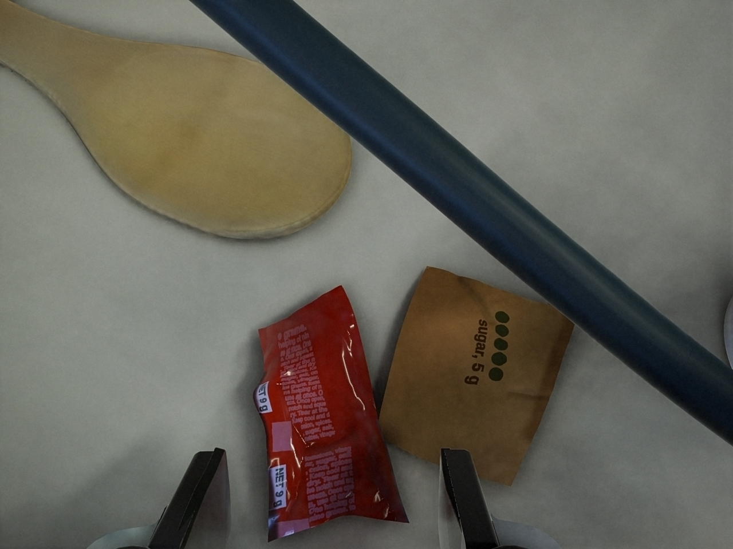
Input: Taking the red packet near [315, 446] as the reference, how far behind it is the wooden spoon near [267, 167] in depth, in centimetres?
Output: approximately 4.2 cm
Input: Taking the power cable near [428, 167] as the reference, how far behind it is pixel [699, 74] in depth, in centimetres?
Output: approximately 14.7 cm
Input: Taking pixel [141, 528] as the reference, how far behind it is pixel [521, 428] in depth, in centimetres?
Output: approximately 5.7 cm
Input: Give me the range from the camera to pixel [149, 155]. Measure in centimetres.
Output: approximately 21.9 cm
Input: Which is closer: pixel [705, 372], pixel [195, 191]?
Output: pixel [705, 372]
